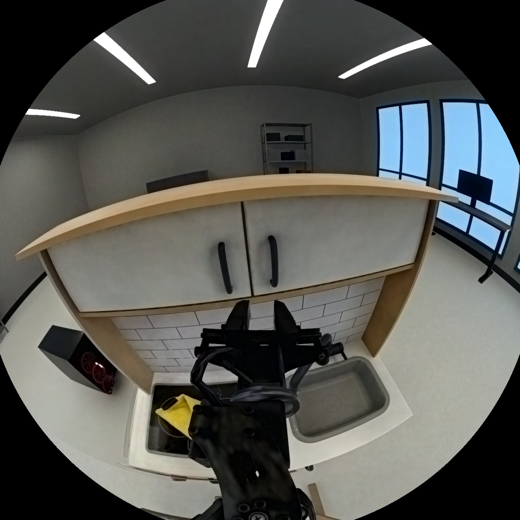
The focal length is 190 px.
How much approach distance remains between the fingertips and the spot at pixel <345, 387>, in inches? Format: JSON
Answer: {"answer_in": 4.3}
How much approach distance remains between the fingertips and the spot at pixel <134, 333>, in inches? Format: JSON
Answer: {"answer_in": 3.8}
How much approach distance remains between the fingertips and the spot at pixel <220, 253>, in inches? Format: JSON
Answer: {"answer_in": 0.6}
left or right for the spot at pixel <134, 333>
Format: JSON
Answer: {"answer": "left"}
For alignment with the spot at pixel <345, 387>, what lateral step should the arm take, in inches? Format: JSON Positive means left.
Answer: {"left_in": -9.0}
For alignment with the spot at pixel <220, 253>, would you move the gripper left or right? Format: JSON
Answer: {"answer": "left"}
